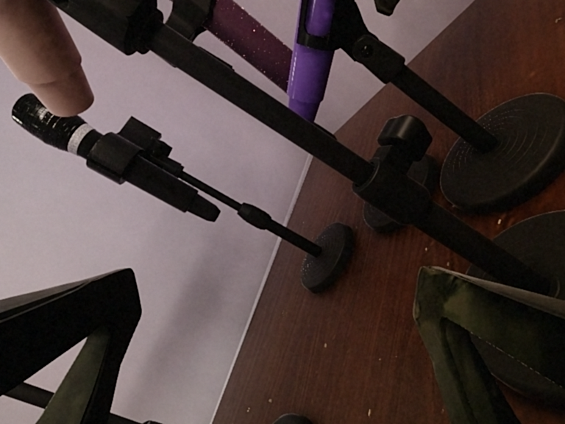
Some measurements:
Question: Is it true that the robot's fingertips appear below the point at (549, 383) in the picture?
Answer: No.

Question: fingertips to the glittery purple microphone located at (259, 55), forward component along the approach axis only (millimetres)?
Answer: In the pointing direction, the distance still to close between the jaws and the glittery purple microphone located at (259, 55) is 286 millimeters.

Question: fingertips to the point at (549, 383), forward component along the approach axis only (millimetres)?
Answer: In the pointing direction, the distance still to close between the jaws and the point at (549, 383) is 44 millimeters.

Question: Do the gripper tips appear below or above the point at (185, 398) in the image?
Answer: In the image, the gripper tips are above the point at (185, 398).

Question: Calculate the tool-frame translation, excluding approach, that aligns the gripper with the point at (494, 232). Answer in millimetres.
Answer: The alignment correction needed for the point at (494, 232) in the end effector's frame is 169 millimeters to the right and 59 millimeters down.

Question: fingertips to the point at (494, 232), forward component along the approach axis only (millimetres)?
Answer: In the pointing direction, the distance still to close between the jaws and the point at (494, 232) is 158 millimeters.

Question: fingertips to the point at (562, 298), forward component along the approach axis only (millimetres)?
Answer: In the pointing direction, the distance still to close between the jaws and the point at (562, 298) is 69 millimeters.

